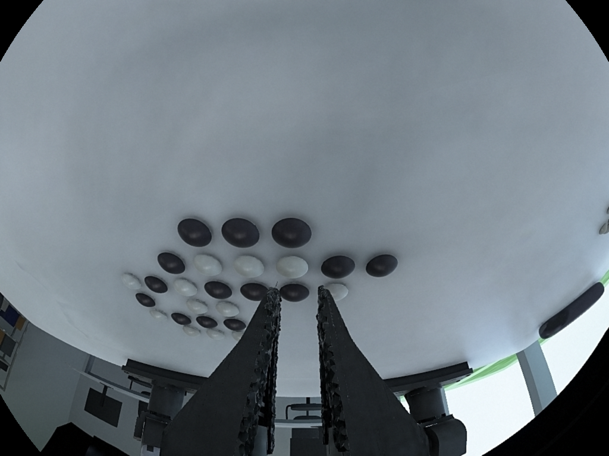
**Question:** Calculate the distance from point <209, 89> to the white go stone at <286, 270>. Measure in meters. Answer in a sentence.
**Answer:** The real-world distance between point <209, 89> and the white go stone at <286, 270> is approximately 0.090 m.

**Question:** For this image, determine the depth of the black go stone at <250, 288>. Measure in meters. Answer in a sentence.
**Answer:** The estimated depth of the black go stone at <250, 288> from the camera is 0.134 m.

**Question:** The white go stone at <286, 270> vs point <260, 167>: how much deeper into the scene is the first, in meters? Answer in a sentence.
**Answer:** From the camera, the white go stone at <286, 270> is more distant than point <260, 167> by 0.031 m.

